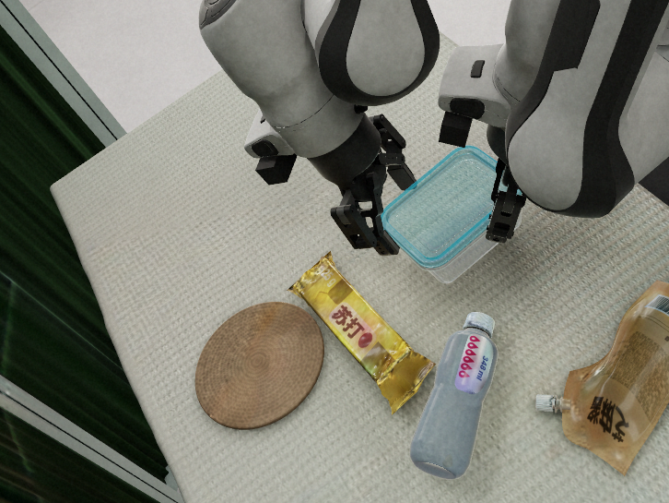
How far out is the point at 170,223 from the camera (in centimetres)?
111.7

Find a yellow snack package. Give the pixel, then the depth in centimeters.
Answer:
[393, 381], 80.1 centimeters

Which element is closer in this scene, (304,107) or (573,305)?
(304,107)

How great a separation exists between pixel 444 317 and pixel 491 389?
0.340 feet

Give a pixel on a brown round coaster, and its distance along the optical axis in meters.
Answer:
[231, 366], 0.923 meters

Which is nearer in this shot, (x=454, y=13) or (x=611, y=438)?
(x=611, y=438)

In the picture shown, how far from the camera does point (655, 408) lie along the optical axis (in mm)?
719

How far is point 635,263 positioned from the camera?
819mm

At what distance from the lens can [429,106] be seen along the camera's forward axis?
3.491ft

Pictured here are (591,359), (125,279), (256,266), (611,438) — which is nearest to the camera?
(611,438)

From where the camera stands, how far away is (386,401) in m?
0.832

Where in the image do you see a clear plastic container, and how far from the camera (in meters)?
[472, 251], 0.851 meters

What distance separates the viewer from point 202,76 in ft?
8.460

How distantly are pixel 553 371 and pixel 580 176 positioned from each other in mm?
311

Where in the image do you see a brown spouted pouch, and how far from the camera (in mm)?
[630,397], 723 mm

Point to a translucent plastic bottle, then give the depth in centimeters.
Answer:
[456,402], 74.3 centimeters

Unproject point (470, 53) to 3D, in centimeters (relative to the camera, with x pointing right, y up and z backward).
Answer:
(12.3, 18.0, -71.1)

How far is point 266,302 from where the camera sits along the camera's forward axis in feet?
3.154

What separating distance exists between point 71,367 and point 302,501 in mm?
716

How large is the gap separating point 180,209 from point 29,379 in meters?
0.405

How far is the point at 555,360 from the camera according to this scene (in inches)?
31.08

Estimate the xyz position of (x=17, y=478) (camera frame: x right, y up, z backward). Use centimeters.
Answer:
(-41.9, -29.9, -103.8)
